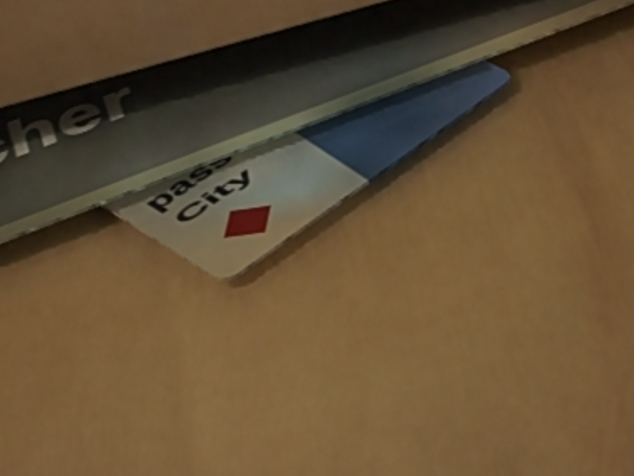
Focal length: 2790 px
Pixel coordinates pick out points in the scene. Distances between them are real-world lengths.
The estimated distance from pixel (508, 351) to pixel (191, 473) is 0.043 meters.
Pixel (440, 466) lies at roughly 0.342 meters from the camera.
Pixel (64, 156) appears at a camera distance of 0.409 meters.
